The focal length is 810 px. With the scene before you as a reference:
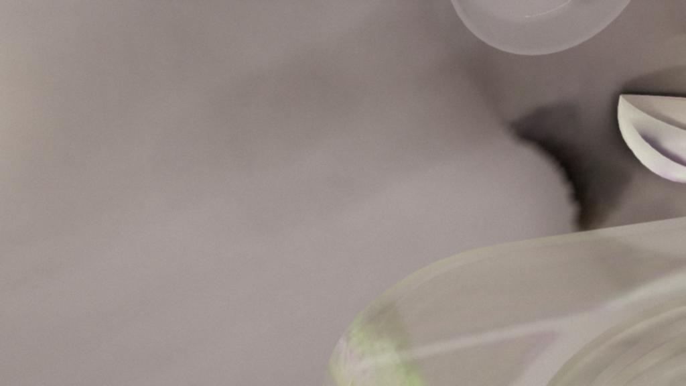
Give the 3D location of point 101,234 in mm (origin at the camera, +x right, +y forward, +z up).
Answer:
(-80, 270, -14)

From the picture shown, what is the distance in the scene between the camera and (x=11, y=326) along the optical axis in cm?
28.5

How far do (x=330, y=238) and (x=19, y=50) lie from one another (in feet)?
0.38

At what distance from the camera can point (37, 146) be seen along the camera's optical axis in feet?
0.82

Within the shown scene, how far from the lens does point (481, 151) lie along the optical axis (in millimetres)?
273

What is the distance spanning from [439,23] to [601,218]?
0.331 ft

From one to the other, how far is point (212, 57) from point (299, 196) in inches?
2.24

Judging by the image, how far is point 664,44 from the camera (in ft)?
0.86

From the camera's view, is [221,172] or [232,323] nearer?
[221,172]

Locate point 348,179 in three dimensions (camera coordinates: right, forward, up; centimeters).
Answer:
(0.2, 27.2, 0.4)

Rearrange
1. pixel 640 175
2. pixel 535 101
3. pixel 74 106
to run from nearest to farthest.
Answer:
pixel 74 106, pixel 535 101, pixel 640 175

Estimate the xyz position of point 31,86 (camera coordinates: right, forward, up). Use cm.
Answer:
(-9.2, 24.0, 3.2)

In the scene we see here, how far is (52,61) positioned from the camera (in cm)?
23.7

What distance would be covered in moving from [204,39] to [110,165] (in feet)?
0.17

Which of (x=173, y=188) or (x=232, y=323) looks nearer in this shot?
(x=173, y=188)

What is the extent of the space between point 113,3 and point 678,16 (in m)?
0.17

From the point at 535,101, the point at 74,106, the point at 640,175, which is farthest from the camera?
the point at 640,175

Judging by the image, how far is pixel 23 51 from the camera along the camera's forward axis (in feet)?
0.77

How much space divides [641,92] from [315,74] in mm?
109

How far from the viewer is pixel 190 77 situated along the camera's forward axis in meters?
0.24

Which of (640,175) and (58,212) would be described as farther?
(640,175)

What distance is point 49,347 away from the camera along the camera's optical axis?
292 millimetres

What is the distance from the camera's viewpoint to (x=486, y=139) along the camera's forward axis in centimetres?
27.1
